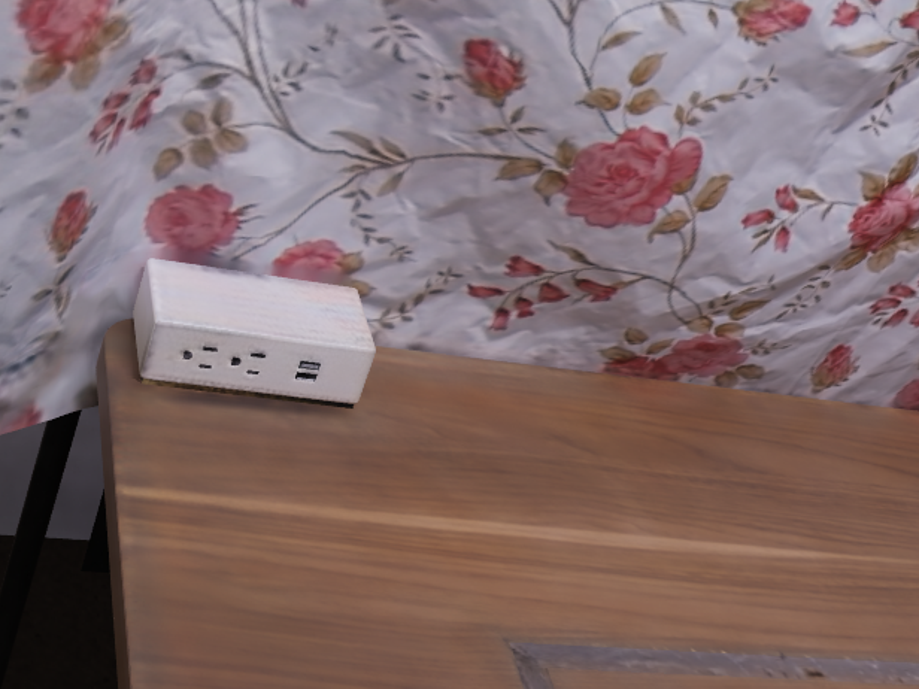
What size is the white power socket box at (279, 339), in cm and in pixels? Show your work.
Real span ≈ 14.9 cm
Edge pixels: (134, 319), (374, 353)
Span in pixels = sqrt((374 - 134)^2 + (353 - 319)^2) = 242 px
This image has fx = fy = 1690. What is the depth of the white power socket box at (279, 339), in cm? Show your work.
Depth = focal length * real span / span in pixels = 1690 * 14.9 / 242 = 104.1 cm
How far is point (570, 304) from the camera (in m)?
1.141
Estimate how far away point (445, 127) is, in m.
1.021
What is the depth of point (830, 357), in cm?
122.9
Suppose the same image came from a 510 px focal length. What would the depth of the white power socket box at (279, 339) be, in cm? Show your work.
Depth = focal length * real span / span in pixels = 510 * 14.9 / 242 = 31.4 cm
